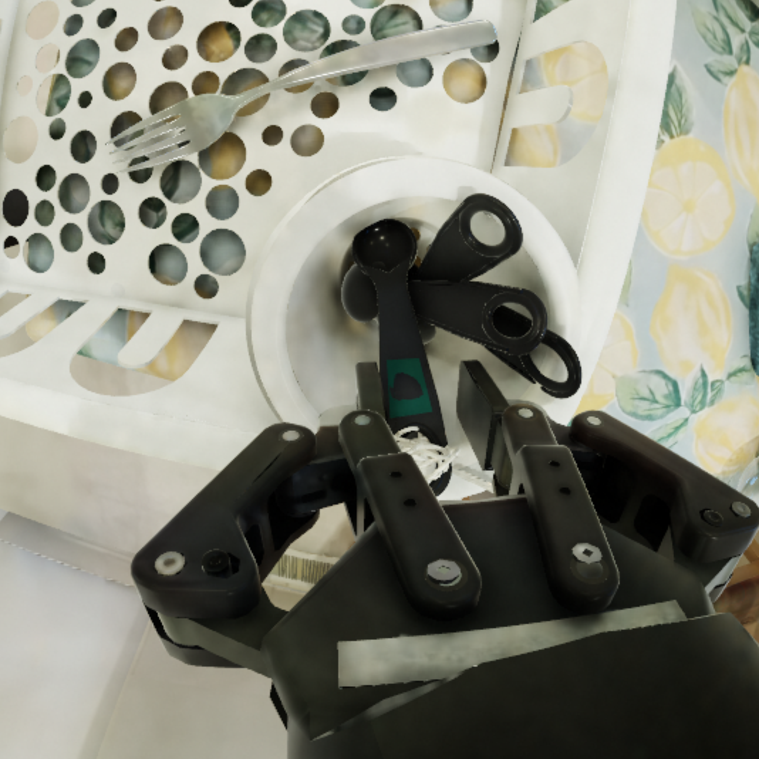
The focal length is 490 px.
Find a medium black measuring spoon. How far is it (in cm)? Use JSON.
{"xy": [447, 311], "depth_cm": 19.1}
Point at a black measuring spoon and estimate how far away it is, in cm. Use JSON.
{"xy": [569, 353], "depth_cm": 15.4}
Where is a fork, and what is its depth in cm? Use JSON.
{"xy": [218, 115], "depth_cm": 21.9}
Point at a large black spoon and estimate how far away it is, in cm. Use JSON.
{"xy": [455, 246], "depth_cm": 17.1}
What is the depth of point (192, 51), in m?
0.209
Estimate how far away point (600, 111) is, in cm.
22.2
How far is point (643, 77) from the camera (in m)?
0.125
